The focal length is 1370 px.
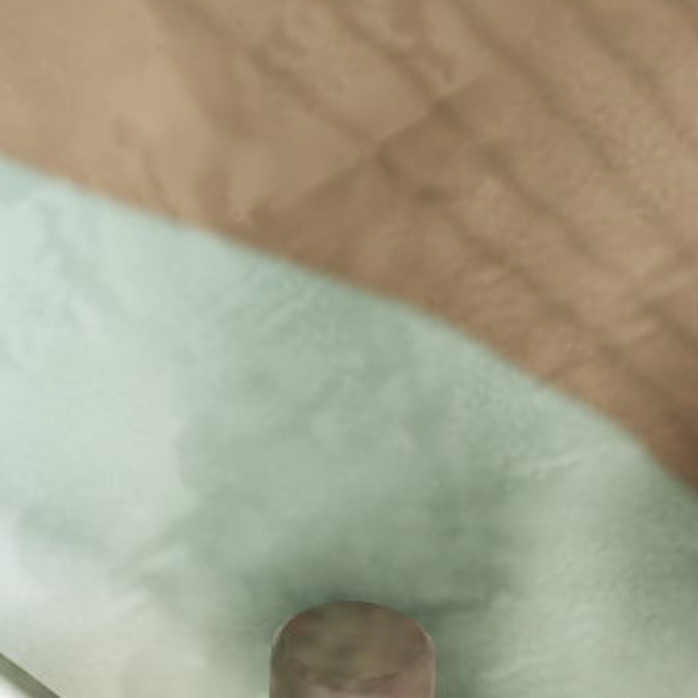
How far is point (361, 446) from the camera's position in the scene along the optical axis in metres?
0.211

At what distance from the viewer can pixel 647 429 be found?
0.210 meters

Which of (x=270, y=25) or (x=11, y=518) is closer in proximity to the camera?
(x=270, y=25)

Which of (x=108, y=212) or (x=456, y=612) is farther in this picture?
(x=456, y=612)

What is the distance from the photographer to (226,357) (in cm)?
20.6

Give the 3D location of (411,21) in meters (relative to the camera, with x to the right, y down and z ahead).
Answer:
(0.009, -0.045, 0.190)

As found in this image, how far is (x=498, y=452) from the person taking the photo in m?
0.211

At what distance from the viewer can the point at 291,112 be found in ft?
0.637

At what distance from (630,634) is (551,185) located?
75mm

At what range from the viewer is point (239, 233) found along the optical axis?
0.655ft

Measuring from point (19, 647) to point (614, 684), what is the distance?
0.097m

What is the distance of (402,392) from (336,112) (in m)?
0.043

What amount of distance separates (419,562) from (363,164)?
6.4 centimetres

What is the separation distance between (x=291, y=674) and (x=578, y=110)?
3.56 inches

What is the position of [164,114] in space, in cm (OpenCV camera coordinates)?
(-2.6, -3.3, 19.4)

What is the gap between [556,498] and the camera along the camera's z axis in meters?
0.214

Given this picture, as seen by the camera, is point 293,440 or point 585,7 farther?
point 293,440

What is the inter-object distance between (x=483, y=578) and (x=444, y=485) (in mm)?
17

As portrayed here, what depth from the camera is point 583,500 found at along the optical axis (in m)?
0.214

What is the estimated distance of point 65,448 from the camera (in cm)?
21.0

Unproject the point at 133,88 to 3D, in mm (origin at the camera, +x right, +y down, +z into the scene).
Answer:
(-30, -37, 193)
